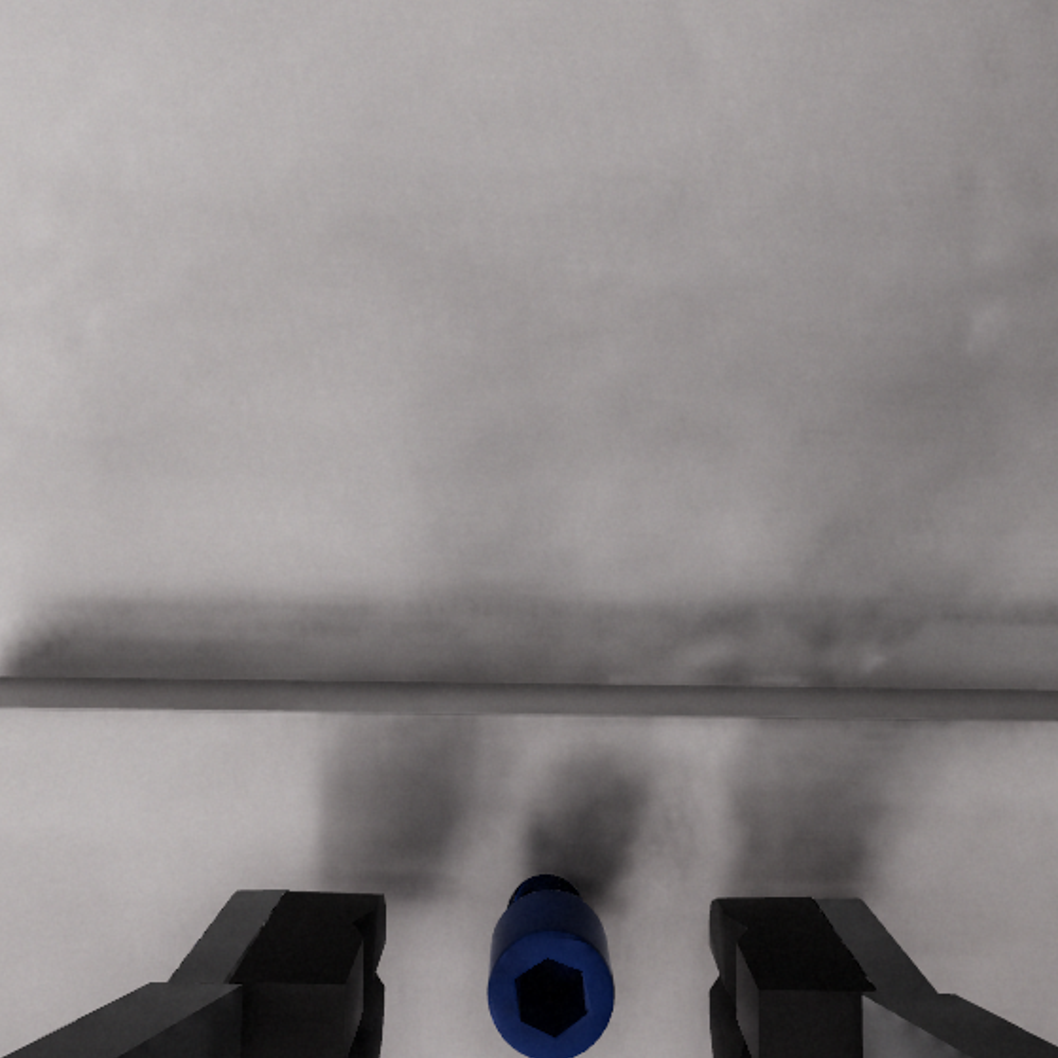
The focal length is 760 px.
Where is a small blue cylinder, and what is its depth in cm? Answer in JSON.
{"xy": [557, 990], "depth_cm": 7.8}
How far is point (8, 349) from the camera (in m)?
0.10
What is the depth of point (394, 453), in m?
0.10
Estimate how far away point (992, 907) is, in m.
0.09
